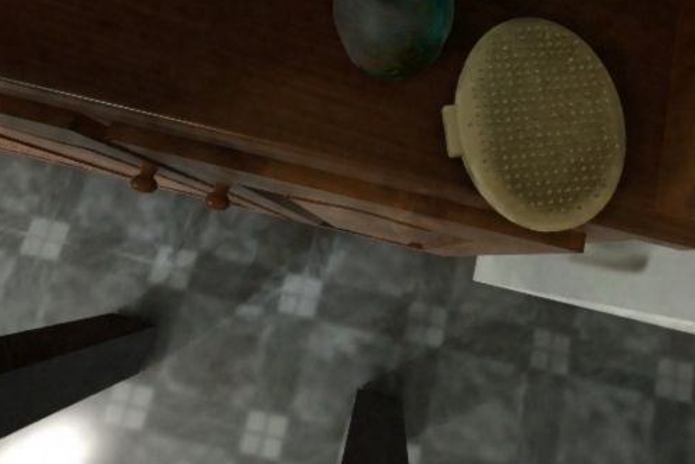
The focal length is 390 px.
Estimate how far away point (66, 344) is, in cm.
68.9
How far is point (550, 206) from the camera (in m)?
0.198
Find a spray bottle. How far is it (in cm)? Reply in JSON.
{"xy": [389, 35], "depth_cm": 17.8}
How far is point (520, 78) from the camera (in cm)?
20.9
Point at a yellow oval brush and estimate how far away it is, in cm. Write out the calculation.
Location: (552, 160)
Edges: (469, 55), (611, 196)
Size in the image = sqrt((611 - 469)**2 + (196 - 55)**2) = 200 px
True size ~ 10.6 cm
Depth = focal length * true size / size in the image = 390 * 10.6 / 200 = 20.7 cm
